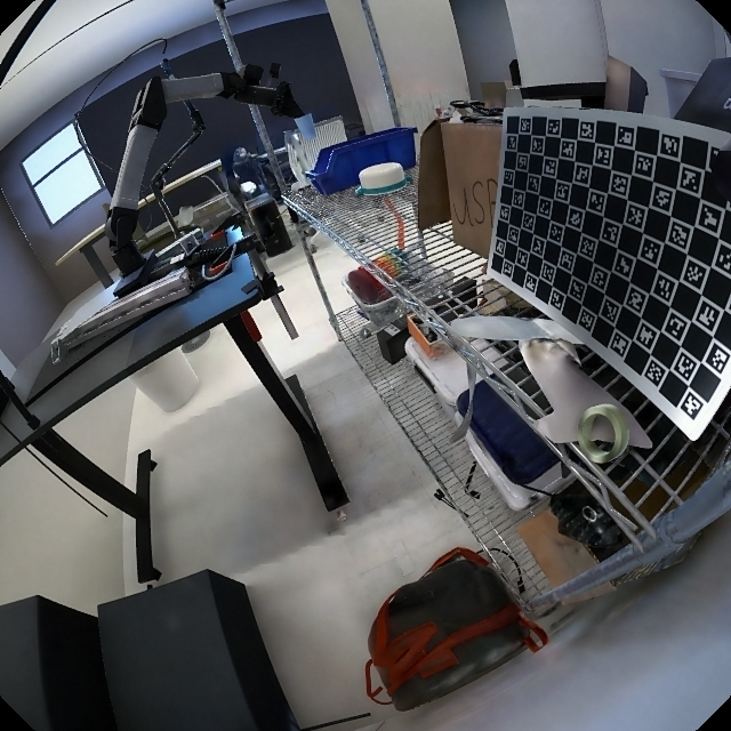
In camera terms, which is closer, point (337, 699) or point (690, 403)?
point (690, 403)

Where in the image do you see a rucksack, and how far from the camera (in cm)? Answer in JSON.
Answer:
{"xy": [432, 653], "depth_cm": 50.3}

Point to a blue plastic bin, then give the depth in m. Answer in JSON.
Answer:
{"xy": [331, 163], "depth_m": 0.855}

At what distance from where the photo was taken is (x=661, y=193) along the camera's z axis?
0.489ft

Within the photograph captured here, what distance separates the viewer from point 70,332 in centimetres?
55.1

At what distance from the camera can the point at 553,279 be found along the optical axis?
282 mm

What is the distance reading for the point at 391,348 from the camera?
1.153 m

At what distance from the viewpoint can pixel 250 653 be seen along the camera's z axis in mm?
615

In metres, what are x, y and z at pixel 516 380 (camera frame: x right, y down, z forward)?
(0.357, 0.036, 0.747)

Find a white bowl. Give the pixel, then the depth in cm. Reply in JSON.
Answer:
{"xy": [371, 183], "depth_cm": 79.9}

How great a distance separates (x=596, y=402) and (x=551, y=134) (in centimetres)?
24.7

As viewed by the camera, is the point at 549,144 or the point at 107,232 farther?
the point at 107,232

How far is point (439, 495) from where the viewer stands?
94.6cm

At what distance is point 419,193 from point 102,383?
2.024 feet

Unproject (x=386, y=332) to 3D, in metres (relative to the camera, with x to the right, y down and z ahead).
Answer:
(0.072, -0.111, 1.150)

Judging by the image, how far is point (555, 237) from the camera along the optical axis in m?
0.266

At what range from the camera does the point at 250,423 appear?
1346mm

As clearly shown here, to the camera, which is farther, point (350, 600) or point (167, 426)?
point (167, 426)

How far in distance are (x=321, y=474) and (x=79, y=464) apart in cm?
83.7

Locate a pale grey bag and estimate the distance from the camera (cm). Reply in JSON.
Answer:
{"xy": [560, 391], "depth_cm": 26.8}

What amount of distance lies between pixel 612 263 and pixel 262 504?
115.7 cm
